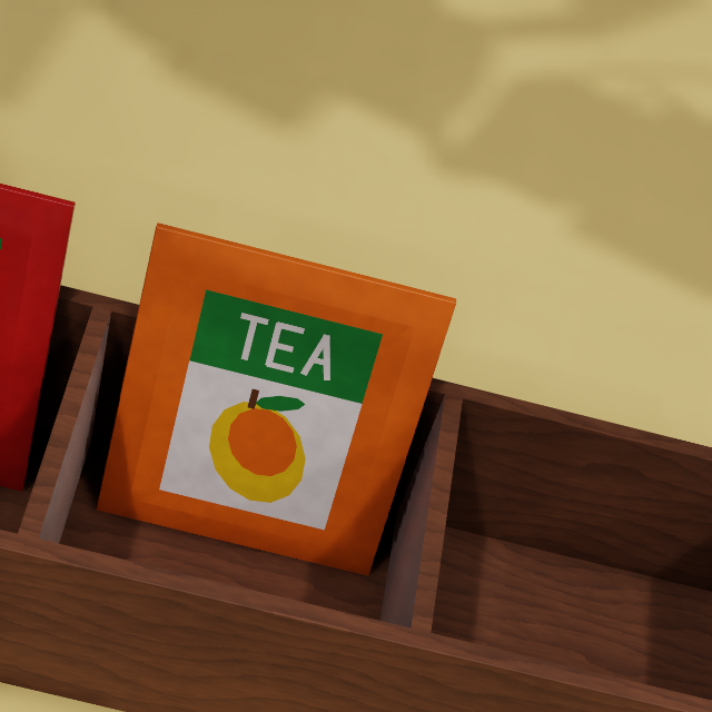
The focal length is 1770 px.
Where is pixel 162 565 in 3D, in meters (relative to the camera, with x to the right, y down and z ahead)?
(-0.043, 0.047, 0.396)

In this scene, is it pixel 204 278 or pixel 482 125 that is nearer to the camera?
pixel 204 278

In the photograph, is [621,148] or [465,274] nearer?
[465,274]

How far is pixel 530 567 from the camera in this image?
0.417 m

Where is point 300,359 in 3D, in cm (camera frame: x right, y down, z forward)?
(-1.2, 0.1, 37.4)

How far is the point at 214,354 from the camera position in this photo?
0.375m

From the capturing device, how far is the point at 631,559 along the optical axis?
0.418m

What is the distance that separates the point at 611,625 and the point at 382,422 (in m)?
0.079

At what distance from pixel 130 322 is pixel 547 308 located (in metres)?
0.141

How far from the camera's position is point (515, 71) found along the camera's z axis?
539 millimetres

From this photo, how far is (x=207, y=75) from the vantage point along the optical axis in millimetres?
509

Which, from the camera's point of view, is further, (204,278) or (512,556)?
(512,556)

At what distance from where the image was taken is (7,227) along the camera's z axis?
0.363 m

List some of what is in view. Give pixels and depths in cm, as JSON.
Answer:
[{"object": "orange sachet", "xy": [239, 436], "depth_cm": 38.5}]

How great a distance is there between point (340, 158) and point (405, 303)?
0.460 feet

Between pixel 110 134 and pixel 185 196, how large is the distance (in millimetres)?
29

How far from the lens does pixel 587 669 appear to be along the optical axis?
1.319 feet

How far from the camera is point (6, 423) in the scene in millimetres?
388
